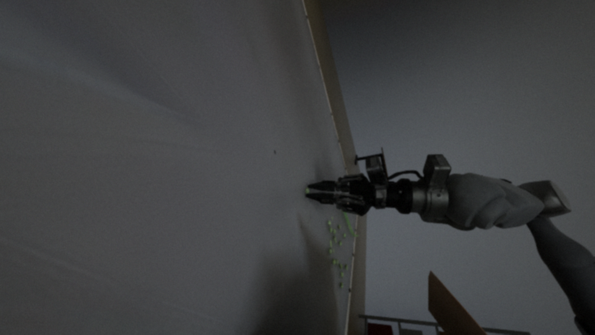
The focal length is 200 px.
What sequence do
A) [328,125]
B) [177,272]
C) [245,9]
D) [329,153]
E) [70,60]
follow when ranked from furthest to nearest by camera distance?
[328,125]
[329,153]
[245,9]
[177,272]
[70,60]

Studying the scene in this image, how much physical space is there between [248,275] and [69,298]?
157 mm

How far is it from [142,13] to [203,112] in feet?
0.309

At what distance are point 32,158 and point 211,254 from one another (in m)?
0.142

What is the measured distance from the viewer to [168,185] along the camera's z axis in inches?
6.86

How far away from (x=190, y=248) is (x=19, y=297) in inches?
3.67

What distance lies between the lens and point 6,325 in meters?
0.094

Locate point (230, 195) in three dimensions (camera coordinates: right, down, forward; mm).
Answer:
(-79, 33, 239)

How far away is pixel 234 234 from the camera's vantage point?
0.234m

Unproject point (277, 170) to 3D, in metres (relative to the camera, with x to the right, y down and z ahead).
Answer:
(-0.034, 0.006, 0.354)

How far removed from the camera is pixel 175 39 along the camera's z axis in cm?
20.8

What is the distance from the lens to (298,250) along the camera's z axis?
14.65 inches

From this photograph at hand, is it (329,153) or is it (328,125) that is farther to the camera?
(328,125)

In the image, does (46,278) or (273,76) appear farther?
(273,76)

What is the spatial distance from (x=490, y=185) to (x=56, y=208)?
0.508m

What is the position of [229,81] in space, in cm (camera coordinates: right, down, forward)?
(-9.2, -11.6, 27.6)

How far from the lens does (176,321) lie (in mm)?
161

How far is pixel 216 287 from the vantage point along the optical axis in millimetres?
200

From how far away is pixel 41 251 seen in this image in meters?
0.107

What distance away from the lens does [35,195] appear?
0.108 m

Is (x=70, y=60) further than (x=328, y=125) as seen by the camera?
No

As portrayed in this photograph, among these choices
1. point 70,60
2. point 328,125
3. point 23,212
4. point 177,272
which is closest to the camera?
point 23,212
